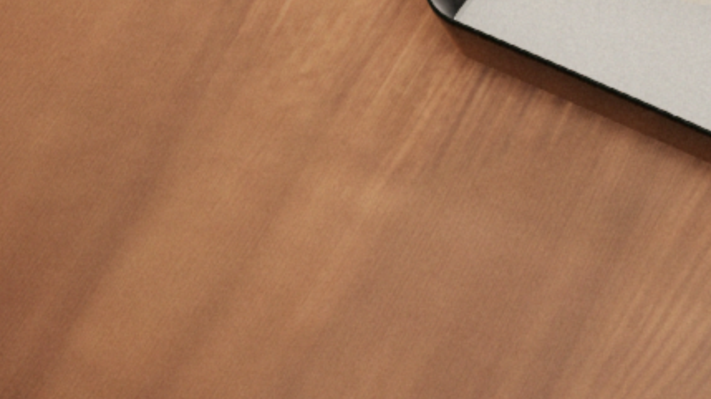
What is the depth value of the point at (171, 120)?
1.31 metres
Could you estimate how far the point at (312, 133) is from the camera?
1.29 metres
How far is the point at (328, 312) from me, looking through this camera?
1.24 metres
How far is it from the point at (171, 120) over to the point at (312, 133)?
0.07 metres
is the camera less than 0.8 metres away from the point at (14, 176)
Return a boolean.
false
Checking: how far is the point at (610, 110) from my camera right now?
1.25 metres
